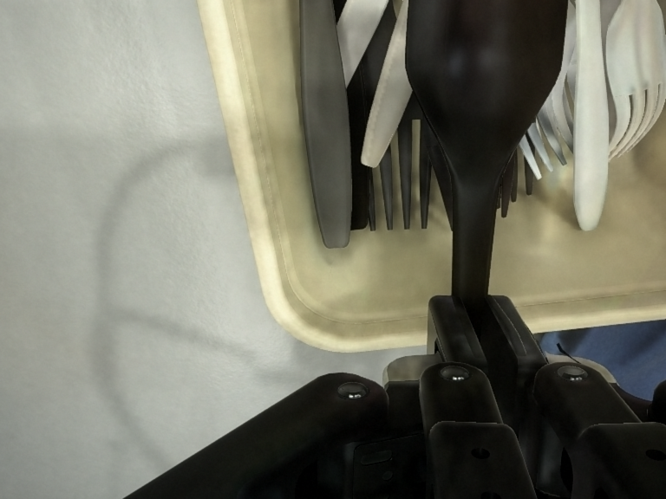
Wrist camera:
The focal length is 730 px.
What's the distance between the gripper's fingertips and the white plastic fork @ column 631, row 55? About 103 mm.
